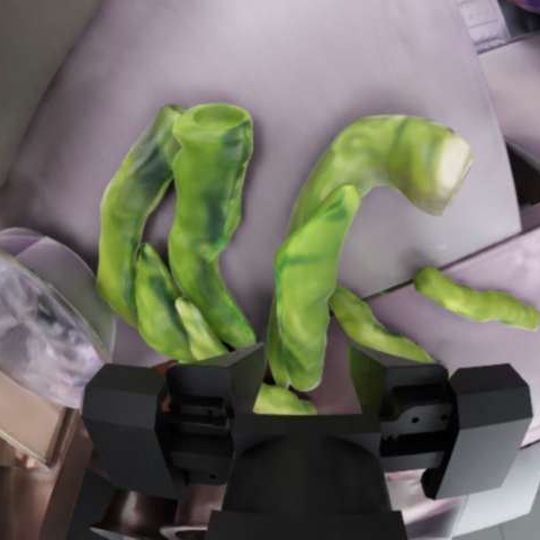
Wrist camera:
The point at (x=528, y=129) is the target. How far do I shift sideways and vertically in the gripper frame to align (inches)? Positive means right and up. +10, +7
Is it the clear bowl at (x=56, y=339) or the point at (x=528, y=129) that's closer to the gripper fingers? clear bowl
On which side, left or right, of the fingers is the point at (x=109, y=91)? left
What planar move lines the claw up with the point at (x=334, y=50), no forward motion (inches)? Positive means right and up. +1, +7
